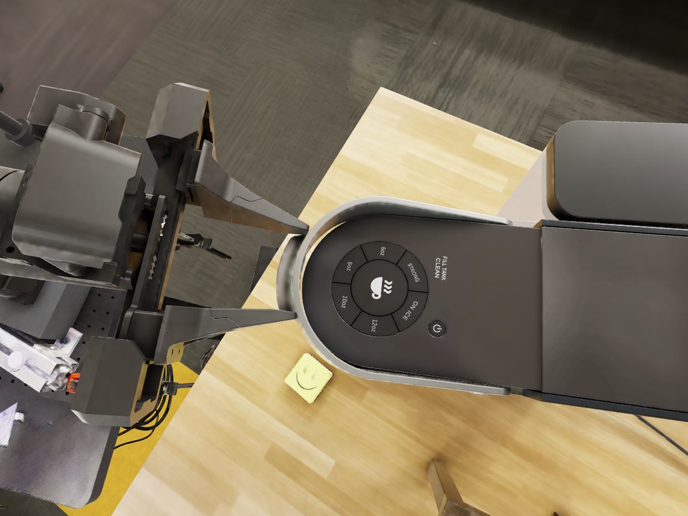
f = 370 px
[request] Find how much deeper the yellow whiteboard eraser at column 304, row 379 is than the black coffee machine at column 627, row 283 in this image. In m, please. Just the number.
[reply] 0.292
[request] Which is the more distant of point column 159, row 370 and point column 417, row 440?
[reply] point column 417, row 440
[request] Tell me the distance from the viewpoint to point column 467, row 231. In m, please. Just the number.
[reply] 0.257
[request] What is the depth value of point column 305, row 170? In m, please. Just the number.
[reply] 1.472
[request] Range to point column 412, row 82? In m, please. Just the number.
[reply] 1.511
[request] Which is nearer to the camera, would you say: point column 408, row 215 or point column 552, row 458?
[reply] point column 408, row 215
